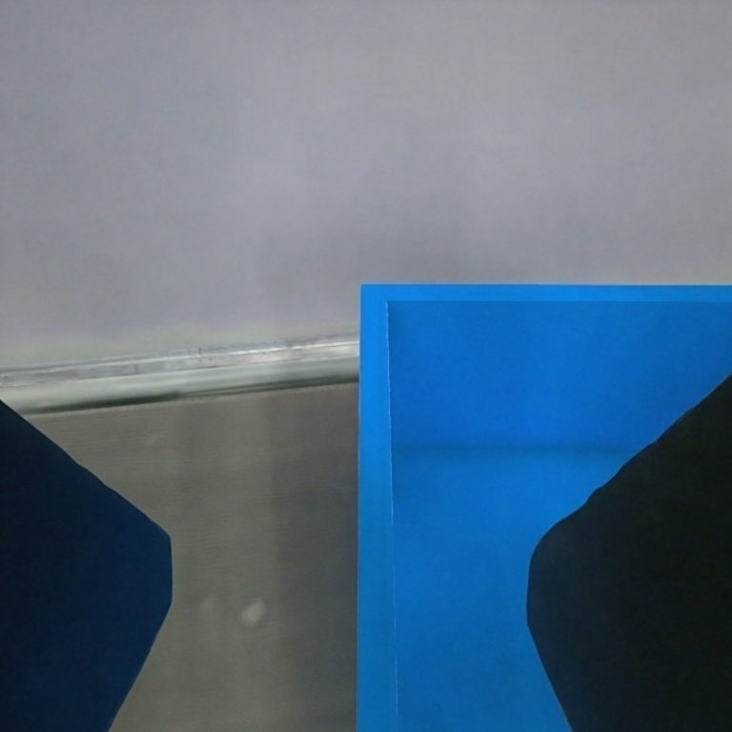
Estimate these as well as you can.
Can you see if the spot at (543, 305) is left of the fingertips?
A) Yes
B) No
B)

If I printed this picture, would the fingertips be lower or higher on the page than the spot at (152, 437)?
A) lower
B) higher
A)

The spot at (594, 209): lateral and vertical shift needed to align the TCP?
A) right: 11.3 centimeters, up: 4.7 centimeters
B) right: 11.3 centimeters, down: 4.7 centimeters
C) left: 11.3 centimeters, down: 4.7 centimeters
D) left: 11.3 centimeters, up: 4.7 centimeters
A)

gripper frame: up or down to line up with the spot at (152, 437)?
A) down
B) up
A)

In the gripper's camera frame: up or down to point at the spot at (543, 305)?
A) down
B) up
B)

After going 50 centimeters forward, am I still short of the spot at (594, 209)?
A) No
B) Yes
A)

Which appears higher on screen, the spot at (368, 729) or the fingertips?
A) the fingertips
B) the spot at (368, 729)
A)

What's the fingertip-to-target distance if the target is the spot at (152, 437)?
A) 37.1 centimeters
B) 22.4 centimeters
B)

